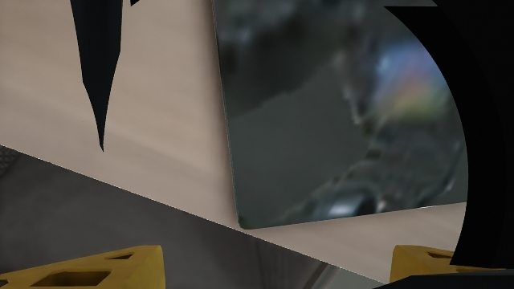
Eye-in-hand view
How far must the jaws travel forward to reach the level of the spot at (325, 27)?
5.8 inches.

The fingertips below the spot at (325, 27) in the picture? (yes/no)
Yes.

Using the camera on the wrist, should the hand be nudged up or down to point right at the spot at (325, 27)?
Up.

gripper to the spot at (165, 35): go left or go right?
Left.

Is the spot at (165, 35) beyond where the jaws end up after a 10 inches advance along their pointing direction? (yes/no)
No.

